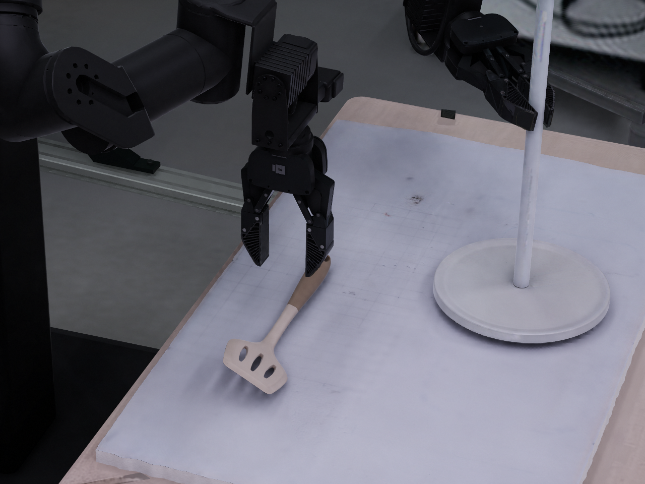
In this picture, how far from the camera is the white utensil stand @ (543, 301)? Answer: approx. 7.7 ft
Give the depth of the slotted spatula @ (267, 346) relative to the camera. Answer: approx. 7.5 ft
depth from camera for the spot at (353, 352) Answer: approx. 7.6 ft
